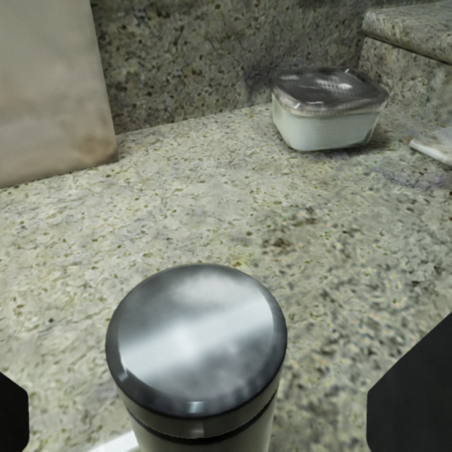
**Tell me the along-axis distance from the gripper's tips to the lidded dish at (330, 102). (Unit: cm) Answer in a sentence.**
Along the gripper's pointing direction, the lidded dish at (330, 102) lies ahead of the fingertips by 37.4 centimetres.

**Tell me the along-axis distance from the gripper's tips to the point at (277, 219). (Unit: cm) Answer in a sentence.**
Along the gripper's pointing direction, the point at (277, 219) lies ahead of the fingertips by 31.1 centimetres.

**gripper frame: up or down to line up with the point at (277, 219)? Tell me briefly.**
It's up.

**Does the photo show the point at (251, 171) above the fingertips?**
Yes.

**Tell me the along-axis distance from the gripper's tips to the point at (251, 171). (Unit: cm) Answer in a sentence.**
Along the gripper's pointing direction, the point at (251, 171) lies ahead of the fingertips by 38.5 centimetres.

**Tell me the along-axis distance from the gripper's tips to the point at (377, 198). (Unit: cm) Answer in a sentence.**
Along the gripper's pointing direction, the point at (377, 198) lies ahead of the fingertips by 34.0 centimetres.

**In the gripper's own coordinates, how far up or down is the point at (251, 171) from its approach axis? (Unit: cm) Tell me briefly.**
It's 8.6 centimetres up in the gripper's frame.

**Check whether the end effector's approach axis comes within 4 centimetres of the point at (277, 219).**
No

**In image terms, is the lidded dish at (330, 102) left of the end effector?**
No

